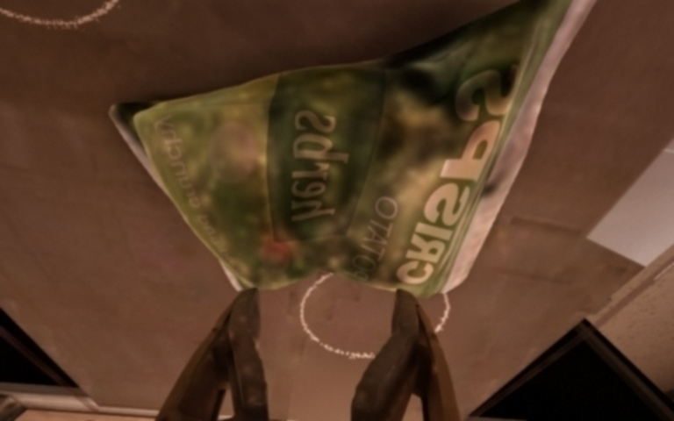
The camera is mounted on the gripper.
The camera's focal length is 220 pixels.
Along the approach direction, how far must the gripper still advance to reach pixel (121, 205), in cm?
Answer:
2.6 cm in the pointing direction.
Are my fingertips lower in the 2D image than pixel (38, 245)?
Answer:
Yes.
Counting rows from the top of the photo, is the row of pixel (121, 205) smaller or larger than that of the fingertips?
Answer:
The row number is smaller for pixel (121, 205).
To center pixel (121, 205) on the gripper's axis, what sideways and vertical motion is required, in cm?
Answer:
Aligning the claw with pixel (121, 205) in the gripper frame takes 15.6 cm left and 6.2 cm up.
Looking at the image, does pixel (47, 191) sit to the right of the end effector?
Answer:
No
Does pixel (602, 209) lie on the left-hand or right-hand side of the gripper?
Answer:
Should be right.
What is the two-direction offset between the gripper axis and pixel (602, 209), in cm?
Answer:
The gripper should go 20.7 cm right and 5.9 cm up.
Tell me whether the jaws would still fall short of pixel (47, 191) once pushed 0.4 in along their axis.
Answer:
Yes
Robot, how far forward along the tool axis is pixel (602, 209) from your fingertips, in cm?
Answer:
Pixel (602, 209): 2.4 cm.
